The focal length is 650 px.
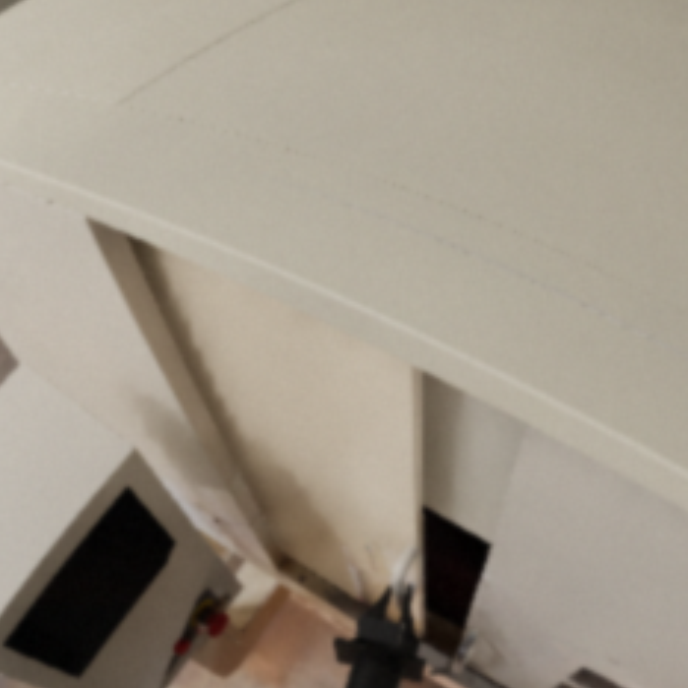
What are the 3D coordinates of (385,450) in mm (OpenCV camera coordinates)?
(35, 89, 544)

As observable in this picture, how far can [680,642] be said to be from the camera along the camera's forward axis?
451mm

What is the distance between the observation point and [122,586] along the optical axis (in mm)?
653

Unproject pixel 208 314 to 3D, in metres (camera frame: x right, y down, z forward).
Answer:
(-0.118, -0.028, 0.568)

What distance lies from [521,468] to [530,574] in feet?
0.572

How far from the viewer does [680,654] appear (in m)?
0.464

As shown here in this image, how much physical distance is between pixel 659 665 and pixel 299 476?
441mm

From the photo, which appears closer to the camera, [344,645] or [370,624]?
[370,624]

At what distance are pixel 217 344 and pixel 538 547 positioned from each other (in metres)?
0.340

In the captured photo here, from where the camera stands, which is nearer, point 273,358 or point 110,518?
point 273,358

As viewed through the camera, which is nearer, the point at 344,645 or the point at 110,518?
the point at 110,518

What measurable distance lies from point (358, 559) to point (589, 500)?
500 millimetres

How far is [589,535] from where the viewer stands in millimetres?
434

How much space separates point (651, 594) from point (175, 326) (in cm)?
49.5

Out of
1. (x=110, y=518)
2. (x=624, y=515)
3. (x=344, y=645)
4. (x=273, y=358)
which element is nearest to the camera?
(x=624, y=515)

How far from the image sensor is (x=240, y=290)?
500 millimetres

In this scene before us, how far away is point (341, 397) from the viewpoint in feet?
1.719

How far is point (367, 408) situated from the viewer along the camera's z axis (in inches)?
20.08

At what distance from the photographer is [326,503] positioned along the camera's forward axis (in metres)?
0.748

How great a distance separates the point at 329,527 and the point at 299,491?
0.244 feet

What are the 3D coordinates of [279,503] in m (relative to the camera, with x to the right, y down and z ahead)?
(-0.092, 0.216, 0.878)

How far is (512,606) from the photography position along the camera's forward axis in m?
0.630

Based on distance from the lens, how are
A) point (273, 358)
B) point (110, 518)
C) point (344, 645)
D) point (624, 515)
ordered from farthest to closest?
point (344, 645) → point (110, 518) → point (273, 358) → point (624, 515)
